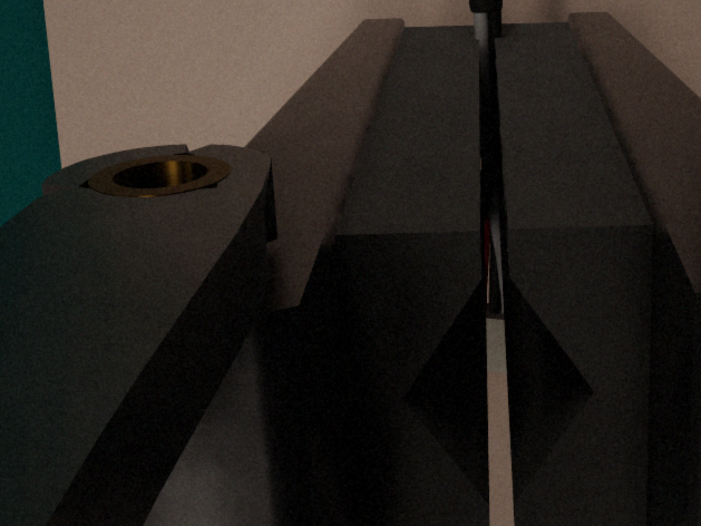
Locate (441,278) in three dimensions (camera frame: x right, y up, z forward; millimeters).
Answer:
(5, -1, 62)

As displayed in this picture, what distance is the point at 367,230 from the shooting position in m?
0.062

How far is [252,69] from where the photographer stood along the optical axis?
0.525 ft

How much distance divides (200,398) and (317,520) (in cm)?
1.6

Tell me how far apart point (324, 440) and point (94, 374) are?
0.023 metres

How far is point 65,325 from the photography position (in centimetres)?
3.7

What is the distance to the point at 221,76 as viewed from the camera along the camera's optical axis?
0.162 metres

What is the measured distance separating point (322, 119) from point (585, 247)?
0.087ft

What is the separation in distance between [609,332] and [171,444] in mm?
32

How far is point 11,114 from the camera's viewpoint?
17.9 centimetres

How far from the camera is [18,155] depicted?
179 millimetres

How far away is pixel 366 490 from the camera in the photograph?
0.067 metres

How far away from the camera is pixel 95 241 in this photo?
0.044m

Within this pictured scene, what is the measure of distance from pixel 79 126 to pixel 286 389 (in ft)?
0.422

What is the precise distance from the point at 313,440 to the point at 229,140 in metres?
0.114

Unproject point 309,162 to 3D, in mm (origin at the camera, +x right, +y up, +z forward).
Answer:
(-2, 6, 71)

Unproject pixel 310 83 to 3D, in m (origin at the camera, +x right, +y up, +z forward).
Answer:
(-0.003, 0.014, 0.092)

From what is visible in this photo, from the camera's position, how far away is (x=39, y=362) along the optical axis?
0.115ft
